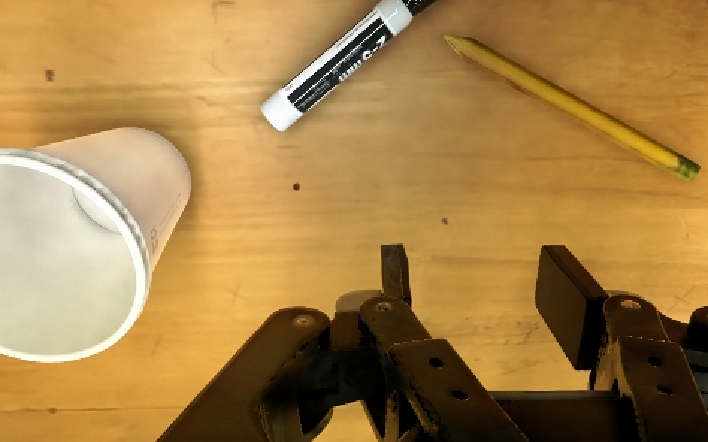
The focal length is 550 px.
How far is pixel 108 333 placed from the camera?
0.24 meters

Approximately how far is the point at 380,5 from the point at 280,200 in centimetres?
12.5

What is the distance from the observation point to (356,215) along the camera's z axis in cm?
33.8

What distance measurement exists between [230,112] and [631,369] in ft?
0.87

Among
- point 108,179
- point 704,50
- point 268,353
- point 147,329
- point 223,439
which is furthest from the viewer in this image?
point 147,329

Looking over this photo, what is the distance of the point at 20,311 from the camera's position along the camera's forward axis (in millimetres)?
254

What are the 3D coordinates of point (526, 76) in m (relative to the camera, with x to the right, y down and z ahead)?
(0.095, -0.080, 0.302)

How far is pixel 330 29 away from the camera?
0.981 feet

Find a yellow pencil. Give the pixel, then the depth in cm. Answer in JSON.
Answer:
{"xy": [677, 167], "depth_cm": 31.9}

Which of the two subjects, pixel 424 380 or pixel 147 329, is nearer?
pixel 424 380

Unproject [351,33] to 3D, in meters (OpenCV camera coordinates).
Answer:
(-0.001, -0.095, 0.285)

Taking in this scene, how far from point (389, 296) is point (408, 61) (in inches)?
8.01

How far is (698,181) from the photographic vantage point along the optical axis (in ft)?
1.07

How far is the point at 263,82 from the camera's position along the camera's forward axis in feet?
1.02

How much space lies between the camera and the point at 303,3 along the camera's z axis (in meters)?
0.29

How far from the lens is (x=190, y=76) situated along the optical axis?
1.017ft

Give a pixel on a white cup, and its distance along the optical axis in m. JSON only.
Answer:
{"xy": [76, 278], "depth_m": 0.285}

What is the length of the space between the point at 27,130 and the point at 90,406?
194 mm

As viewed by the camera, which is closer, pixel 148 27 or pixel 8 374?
pixel 148 27
